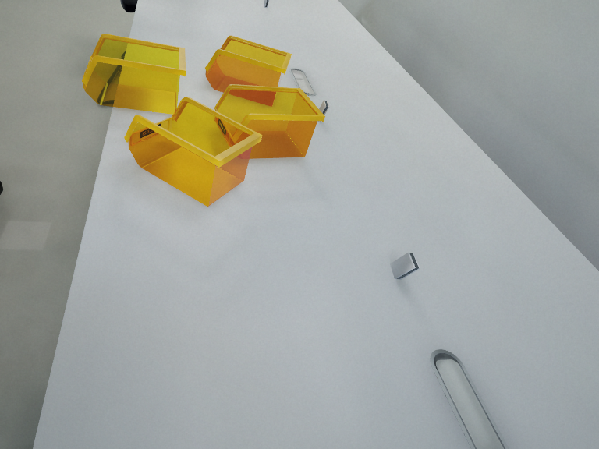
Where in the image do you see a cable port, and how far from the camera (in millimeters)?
[464, 407], 626 millimeters

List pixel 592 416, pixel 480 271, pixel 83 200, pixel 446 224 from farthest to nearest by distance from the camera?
1. pixel 83 200
2. pixel 446 224
3. pixel 480 271
4. pixel 592 416

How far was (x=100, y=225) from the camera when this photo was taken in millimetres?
707

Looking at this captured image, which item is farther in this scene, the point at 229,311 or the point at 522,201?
the point at 522,201

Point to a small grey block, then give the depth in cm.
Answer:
(406, 264), 78.0 cm

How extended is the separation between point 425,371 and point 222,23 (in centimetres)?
160.4

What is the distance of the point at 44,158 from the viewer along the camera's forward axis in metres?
1.916

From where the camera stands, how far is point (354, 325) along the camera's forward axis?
69.0 cm

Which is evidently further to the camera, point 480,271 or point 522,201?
point 522,201

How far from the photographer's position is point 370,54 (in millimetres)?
1941

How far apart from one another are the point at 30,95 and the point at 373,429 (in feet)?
8.453

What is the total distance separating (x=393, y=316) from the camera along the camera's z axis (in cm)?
72.9

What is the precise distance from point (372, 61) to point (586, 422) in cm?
161.4

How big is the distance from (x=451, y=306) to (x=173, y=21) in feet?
4.816

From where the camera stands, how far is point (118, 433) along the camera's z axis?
0.477m

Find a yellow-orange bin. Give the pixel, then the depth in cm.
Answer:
(148, 74), 96.3 cm

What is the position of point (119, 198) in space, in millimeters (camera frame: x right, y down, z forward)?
(-347, -50, 770)

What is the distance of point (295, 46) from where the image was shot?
1.728 metres

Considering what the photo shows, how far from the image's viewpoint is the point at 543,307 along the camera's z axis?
2.818 feet

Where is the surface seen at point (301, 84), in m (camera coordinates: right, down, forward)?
(0.007, -0.500, 1.426)
